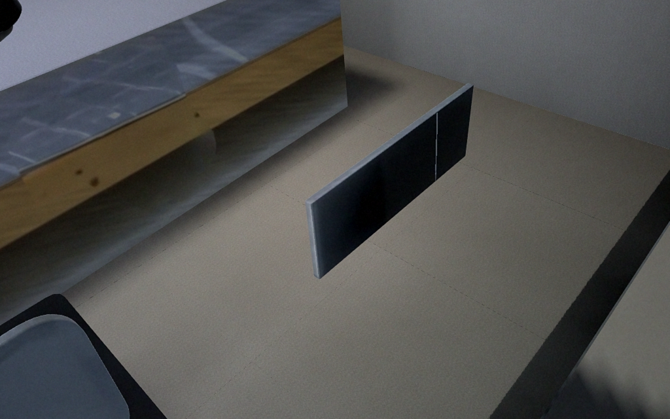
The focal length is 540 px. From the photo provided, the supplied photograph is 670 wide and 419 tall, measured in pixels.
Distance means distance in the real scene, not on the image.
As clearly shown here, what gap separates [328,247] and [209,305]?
134.8 centimetres

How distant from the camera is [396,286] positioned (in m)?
1.760

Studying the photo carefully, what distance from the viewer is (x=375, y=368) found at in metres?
1.533

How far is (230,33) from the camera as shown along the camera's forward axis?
77.40 inches

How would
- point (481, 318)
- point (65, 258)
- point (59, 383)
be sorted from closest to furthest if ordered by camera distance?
point (59, 383)
point (481, 318)
point (65, 258)

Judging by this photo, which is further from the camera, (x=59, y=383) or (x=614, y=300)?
(x=614, y=300)

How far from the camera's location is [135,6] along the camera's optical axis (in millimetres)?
1901

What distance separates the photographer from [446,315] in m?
1.658

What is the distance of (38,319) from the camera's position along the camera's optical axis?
1.416 feet

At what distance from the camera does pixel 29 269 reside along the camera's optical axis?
1.701 metres

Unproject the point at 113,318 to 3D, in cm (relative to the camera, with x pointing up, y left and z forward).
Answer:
(-34.5, 70.2, 172.5)

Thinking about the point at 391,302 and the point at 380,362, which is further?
the point at 391,302

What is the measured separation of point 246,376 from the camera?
1537 mm

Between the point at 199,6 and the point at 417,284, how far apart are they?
3.923ft

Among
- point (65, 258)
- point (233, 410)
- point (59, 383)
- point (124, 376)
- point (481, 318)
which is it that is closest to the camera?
point (59, 383)

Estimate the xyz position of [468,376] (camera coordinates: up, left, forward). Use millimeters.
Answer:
(-458, -368, 1497)

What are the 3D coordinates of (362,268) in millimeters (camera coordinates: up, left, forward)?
(-199, -93, 1828)

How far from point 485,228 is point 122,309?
1.261 metres

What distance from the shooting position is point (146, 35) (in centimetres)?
171.9

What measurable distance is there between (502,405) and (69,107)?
1485mm

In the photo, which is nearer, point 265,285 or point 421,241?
point 265,285

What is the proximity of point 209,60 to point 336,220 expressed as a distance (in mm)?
1623

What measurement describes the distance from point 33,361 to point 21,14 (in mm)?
1882
